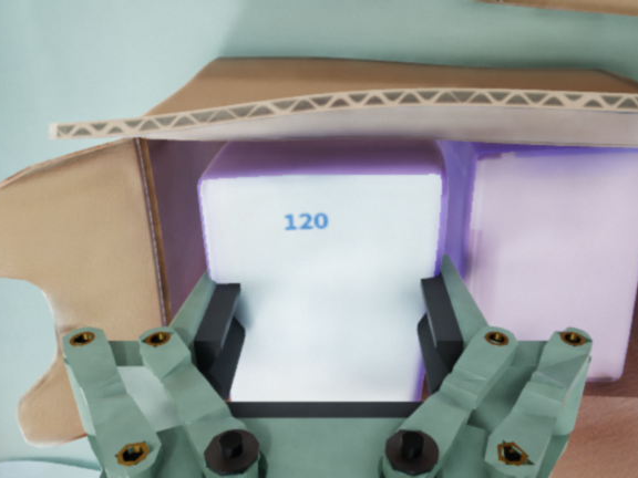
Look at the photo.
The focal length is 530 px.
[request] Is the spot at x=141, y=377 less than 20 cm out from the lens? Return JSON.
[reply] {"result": true}
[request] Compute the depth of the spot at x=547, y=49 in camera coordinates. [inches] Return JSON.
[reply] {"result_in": 11.1}
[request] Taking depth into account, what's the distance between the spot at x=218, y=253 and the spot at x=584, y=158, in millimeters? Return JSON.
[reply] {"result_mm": 124}
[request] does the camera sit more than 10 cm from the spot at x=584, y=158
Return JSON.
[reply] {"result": true}
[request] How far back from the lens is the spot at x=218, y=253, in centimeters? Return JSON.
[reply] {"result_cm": 17.0}
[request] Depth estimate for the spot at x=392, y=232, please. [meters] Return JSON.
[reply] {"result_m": 0.167}
